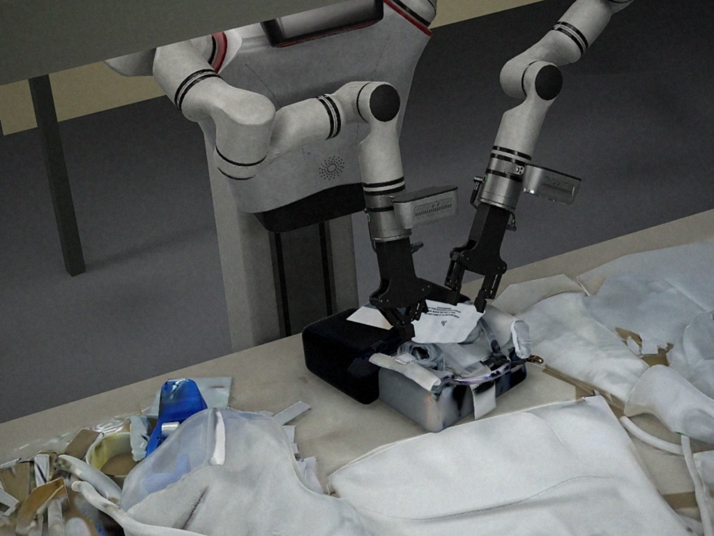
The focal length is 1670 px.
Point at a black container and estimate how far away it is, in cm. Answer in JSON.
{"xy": [344, 344], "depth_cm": 239.4}
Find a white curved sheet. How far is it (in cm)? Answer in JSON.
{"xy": [675, 399], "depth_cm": 229.0}
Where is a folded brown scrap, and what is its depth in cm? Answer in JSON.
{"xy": [28, 511], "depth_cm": 225.0}
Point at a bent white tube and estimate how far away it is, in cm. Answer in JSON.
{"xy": [641, 433], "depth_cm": 230.6}
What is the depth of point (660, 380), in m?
2.312
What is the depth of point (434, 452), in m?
2.311
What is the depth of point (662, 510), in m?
2.172
